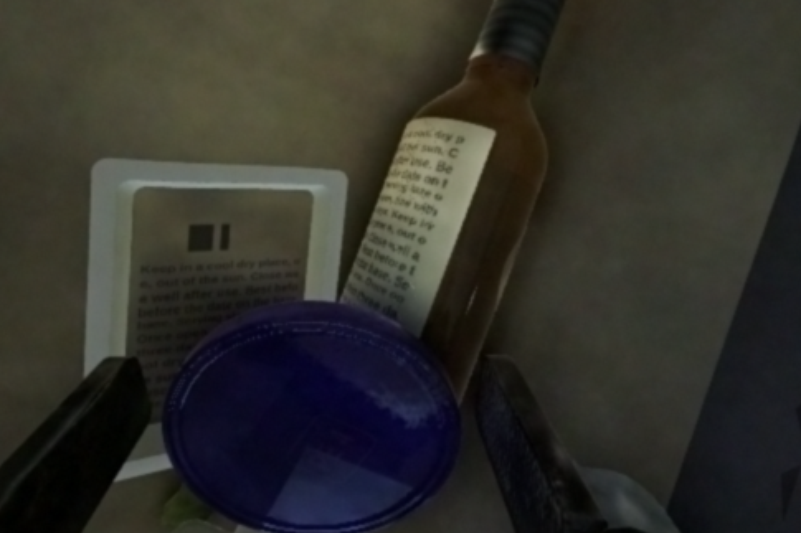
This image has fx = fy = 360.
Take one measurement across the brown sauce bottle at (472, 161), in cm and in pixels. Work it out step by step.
True size ~ 4.7 cm
Edges: (403, 135), (539, 187)
Size in pixels = sqrt((539 - 403)**2 + (187 - 135)**2) = 146 px
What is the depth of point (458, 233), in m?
0.10
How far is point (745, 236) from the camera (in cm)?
8.5
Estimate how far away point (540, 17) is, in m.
0.12
